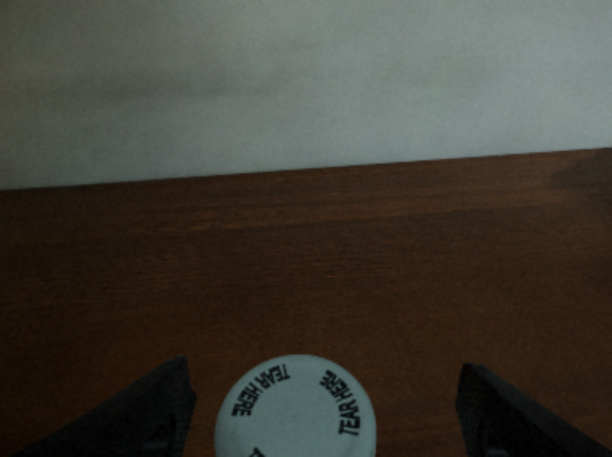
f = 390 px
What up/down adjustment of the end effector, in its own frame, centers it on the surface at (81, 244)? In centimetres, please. 11.9 down
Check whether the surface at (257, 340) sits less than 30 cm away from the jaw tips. Yes
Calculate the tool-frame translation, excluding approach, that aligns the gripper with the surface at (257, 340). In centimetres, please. 5.2 left, 13.6 down
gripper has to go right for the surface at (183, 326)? No
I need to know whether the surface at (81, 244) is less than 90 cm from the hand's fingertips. Yes
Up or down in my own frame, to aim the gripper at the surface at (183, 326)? down
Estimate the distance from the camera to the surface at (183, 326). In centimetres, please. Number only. 32.7
